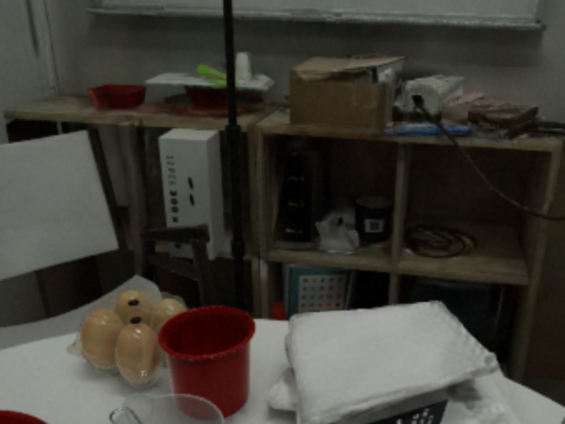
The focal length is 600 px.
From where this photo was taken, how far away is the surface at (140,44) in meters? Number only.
1.803

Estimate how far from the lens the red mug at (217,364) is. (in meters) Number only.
0.539

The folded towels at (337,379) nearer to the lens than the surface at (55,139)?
yep

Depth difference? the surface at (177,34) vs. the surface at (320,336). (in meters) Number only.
1.177

